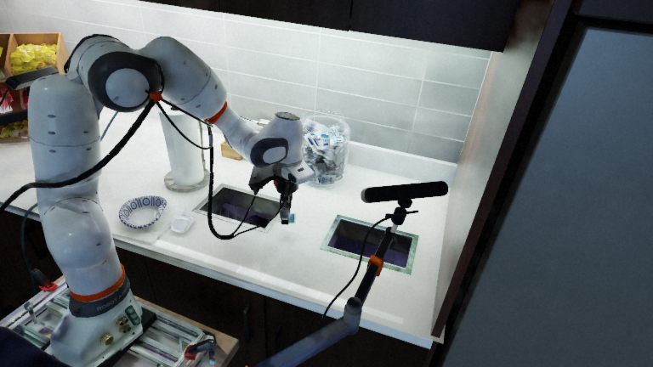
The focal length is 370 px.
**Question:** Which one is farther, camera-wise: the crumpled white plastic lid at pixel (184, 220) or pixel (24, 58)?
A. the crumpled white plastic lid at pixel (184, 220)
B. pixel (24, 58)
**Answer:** B. pixel (24, 58)

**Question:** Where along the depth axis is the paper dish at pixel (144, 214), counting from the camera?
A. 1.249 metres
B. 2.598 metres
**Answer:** A. 1.249 metres

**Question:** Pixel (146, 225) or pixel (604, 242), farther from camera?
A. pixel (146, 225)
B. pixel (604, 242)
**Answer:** A. pixel (146, 225)

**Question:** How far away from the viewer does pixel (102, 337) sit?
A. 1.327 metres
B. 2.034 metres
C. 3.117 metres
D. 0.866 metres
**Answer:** D. 0.866 metres

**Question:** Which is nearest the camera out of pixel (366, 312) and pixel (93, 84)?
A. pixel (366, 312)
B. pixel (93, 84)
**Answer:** B. pixel (93, 84)

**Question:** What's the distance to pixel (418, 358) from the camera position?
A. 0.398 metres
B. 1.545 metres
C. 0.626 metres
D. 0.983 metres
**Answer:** D. 0.983 metres

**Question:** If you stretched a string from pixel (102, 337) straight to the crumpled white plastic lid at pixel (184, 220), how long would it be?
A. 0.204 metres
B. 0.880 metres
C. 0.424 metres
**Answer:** C. 0.424 metres

